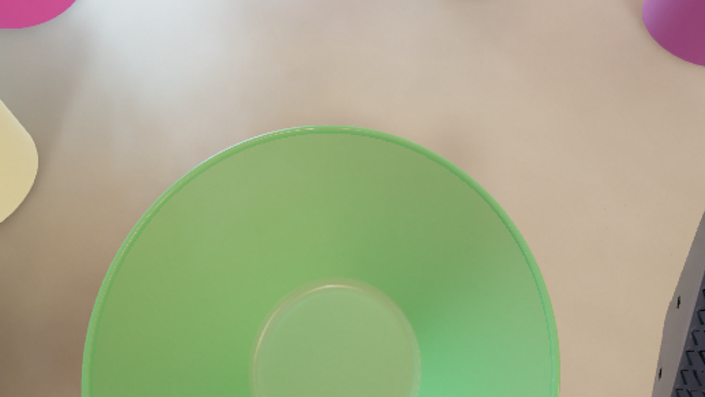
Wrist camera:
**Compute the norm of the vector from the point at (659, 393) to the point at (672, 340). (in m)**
~0.010 m

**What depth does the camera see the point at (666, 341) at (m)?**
Its depth is about 0.072 m.

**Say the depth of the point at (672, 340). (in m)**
Roughly 0.067 m.

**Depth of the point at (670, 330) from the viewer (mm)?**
About 70 mm from the camera.

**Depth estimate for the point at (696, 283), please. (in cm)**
Roughly 5.9 cm.

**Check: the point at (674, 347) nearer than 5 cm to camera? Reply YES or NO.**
NO

